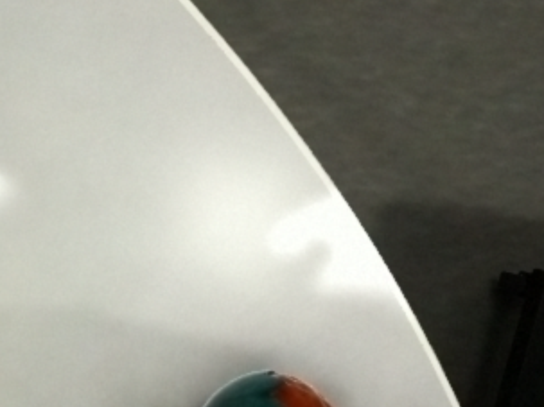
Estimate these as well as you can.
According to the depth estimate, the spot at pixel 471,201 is 97.9 centimeters from the camera.
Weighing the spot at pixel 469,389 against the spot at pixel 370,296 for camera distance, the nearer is the spot at pixel 370,296.
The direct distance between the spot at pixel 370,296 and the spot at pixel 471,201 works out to 85.0 centimeters.
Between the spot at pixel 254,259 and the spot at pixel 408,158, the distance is 81.9 centimeters.
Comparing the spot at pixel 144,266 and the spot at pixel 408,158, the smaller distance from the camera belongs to the spot at pixel 144,266.
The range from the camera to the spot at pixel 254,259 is 16.7 centimeters.
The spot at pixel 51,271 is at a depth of 15.7 centimeters.
